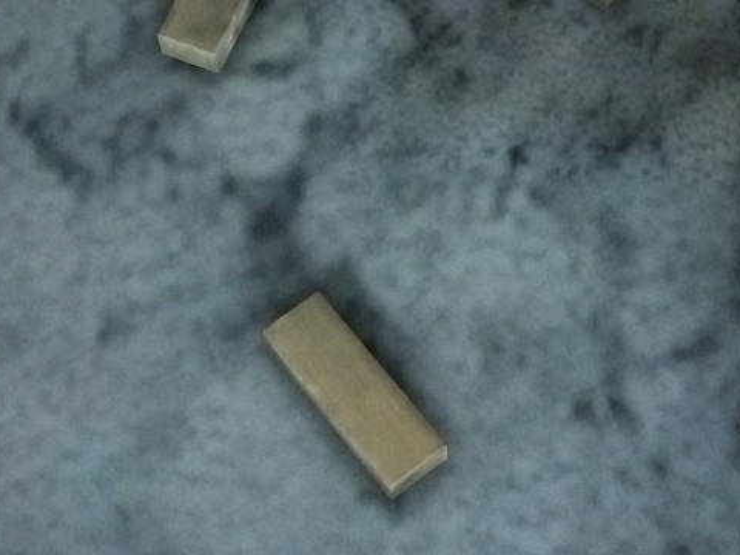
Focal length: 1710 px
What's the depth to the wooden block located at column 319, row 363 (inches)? 23.9
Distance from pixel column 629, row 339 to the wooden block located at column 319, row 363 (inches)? 4.4
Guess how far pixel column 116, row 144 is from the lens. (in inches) 26.2
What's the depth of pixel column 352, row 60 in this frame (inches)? 26.6
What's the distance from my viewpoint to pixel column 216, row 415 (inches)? 24.3
